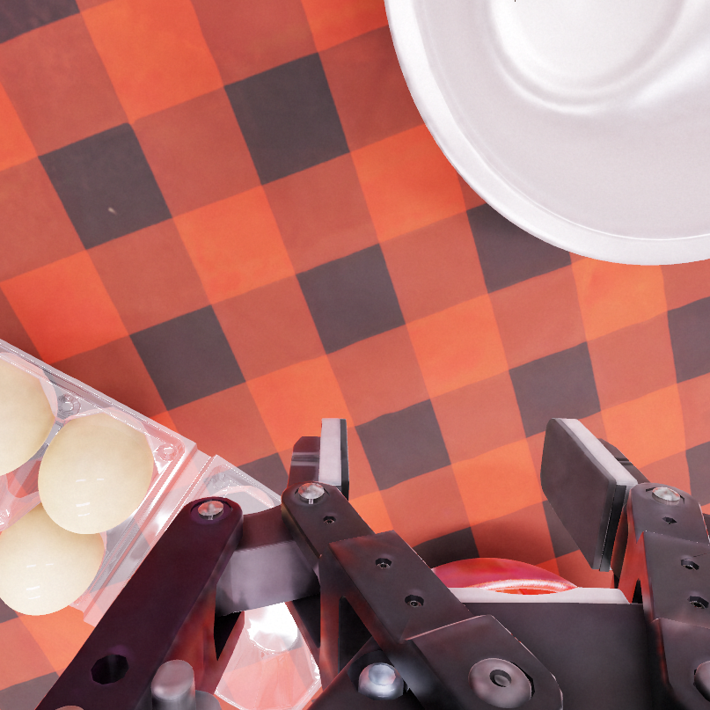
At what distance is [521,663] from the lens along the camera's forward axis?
0.238 ft

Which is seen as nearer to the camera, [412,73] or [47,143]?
[412,73]

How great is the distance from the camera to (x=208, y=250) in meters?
0.273

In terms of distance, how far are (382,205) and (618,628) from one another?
216 mm

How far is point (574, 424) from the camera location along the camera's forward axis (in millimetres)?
160

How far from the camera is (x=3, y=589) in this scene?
9.46 inches

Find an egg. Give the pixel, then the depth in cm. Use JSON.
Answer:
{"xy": [99, 479], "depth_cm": 23.2}

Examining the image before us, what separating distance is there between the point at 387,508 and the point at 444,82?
0.212 metres

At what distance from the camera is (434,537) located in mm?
338

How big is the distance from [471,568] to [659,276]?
167 mm

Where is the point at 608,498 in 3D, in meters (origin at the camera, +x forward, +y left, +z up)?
(0.133, -0.053, -0.030)

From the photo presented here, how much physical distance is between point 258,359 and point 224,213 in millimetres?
68

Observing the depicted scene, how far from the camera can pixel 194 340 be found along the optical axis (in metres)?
0.285

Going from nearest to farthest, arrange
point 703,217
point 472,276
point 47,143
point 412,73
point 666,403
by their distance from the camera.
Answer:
point 412,73
point 703,217
point 47,143
point 472,276
point 666,403

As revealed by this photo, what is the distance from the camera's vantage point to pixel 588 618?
0.093 m

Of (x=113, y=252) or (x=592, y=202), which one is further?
(x=113, y=252)

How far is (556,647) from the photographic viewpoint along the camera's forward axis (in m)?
0.087

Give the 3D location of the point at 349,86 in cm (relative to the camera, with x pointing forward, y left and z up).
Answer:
(26.1, 0.3, 10.9)
